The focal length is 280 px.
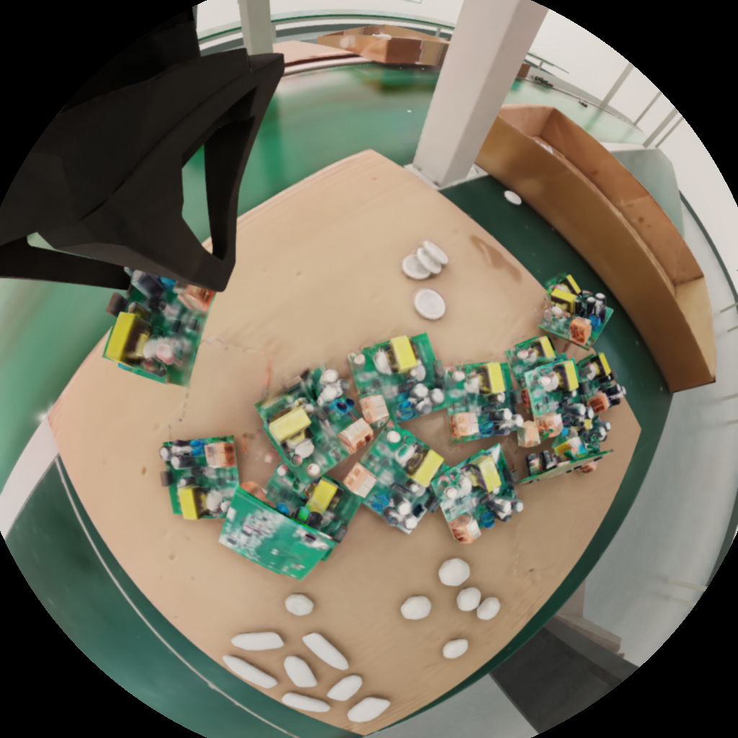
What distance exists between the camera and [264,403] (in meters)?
0.131

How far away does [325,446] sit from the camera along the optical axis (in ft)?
0.436

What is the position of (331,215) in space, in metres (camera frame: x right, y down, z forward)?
(-0.027, -0.111, 0.178)

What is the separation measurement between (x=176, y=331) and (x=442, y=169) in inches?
8.83

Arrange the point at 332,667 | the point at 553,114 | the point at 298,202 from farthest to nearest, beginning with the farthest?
the point at 553,114 → the point at 298,202 → the point at 332,667

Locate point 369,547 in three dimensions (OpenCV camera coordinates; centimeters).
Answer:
(0.0, 9.8, 13.0)

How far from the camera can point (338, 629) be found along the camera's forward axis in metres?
0.114

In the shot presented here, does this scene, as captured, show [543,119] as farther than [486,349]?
Yes

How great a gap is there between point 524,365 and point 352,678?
0.242 meters

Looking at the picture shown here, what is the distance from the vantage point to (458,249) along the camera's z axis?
18.3 centimetres

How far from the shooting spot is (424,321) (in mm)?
165

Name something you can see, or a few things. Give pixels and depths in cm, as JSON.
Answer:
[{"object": "green circuit board", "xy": [152, 317], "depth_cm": 8.5}, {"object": "brown cardboard box", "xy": [576, 195], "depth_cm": 16.3}, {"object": "white frame bar", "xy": [481, 96], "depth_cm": 11.0}, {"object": "white cap", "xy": [434, 309], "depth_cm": 16.6}]

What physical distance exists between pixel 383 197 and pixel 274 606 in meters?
0.291

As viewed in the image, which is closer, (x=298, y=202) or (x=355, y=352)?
(x=355, y=352)

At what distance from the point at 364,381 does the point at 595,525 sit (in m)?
0.219

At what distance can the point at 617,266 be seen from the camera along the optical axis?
7.01 inches

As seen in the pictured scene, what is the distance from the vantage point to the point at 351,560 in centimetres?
12.7

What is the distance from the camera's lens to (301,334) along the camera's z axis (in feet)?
0.507
